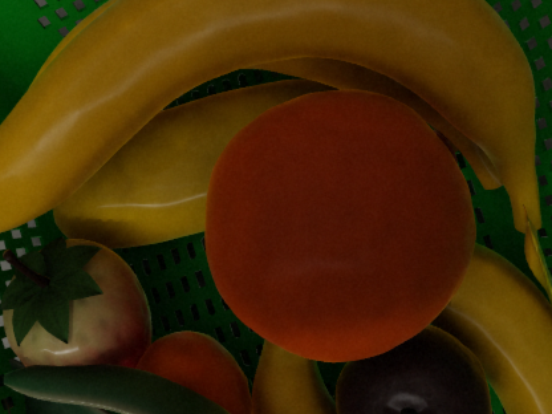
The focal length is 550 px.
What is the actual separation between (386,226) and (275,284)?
2.8cm

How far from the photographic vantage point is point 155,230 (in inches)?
7.32

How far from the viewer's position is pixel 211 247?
0.13 m

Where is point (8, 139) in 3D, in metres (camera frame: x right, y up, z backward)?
(-0.073, 0.020, -0.138)

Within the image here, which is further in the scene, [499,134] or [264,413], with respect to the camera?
[264,413]

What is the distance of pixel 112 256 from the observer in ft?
0.58

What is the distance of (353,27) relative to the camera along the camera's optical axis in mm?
127

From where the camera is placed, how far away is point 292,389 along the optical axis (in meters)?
0.18

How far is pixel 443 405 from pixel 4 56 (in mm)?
212

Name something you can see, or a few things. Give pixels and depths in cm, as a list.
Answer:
- yellow bananas (320, 13): 12.6 cm
- dark purple round fruit (434, 400): 15.1 cm
- small orange fake tangerine (210, 372): 17.4 cm

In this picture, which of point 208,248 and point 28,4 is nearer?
point 208,248

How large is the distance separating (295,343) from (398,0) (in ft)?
0.28

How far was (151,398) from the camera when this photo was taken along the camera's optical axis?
0.504ft

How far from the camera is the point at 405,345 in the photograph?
160 mm

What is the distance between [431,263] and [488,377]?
0.09m

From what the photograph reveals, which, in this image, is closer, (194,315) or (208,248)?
(208,248)

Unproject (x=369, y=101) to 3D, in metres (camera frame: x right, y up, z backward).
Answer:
(0.022, 0.026, -0.132)

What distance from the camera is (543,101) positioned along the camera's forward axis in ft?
0.56
